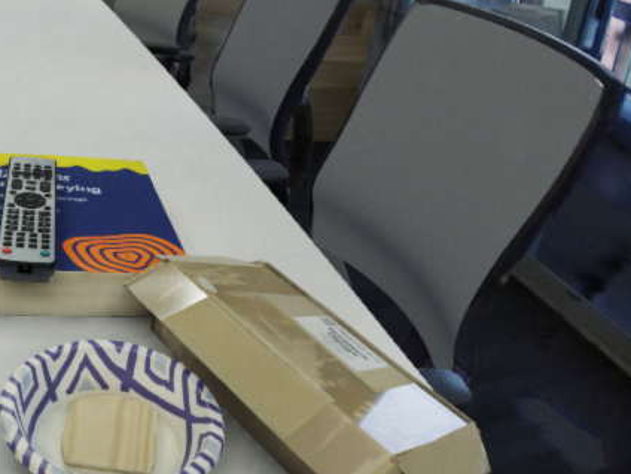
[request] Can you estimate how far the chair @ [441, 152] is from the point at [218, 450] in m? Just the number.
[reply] 0.725
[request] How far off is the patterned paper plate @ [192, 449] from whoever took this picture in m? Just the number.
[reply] 0.454
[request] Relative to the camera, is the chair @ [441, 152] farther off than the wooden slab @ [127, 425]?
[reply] Yes.
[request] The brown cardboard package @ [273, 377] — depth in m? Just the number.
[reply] 0.462
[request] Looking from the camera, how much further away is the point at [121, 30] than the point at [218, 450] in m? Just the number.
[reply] 1.065
